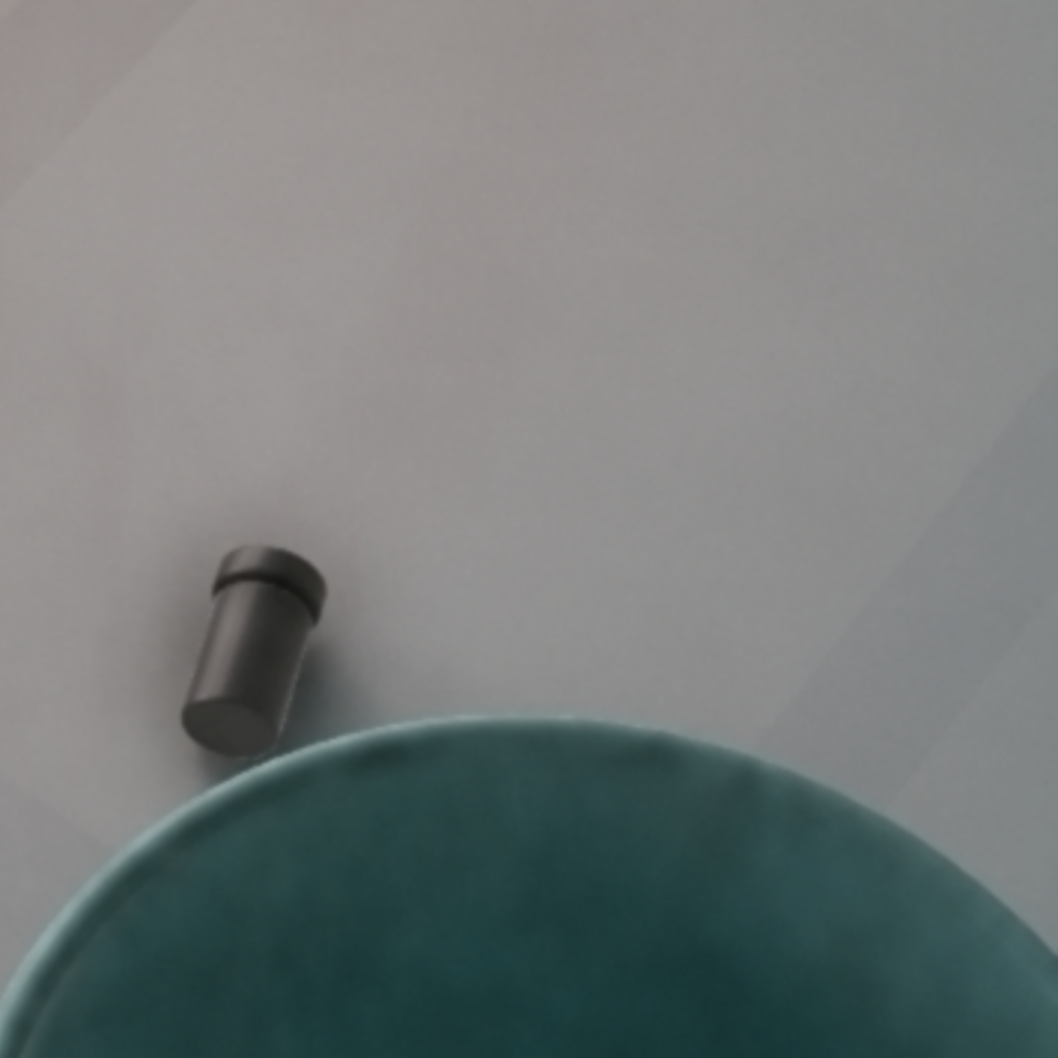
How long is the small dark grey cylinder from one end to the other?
1.7cm

